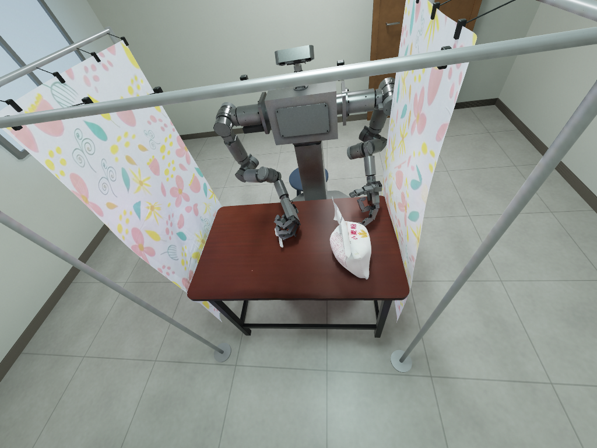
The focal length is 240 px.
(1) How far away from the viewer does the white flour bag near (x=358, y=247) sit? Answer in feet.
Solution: 3.2
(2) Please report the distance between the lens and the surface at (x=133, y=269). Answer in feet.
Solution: 7.5
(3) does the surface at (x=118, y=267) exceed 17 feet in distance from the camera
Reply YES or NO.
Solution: NO.
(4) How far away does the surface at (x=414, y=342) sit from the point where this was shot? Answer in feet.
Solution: 3.7
